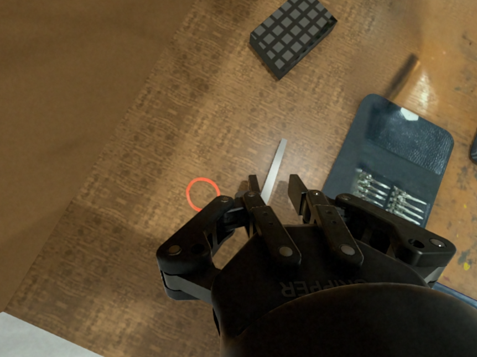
What's the end-to-end length of the black rectangular block?
(A) 89 millimetres
(B) 185 millimetres
(A)
For a two-finger grasp, how wide is the black rectangular block?
(A) 37 millimetres
(B) 55 millimetres
(C) 17 millimetres
(D) 25 millimetres
(B)
How far back from the lens is the screwdriver bit case seen at (409, 166)?
(A) 105 millimetres
(B) 192 millimetres
(B)
From the camera, how far is the metal prying tweezers?
(A) 179 millimetres
(B) 54 millimetres
(C) 327 millimetres
(D) 98 millimetres
(A)
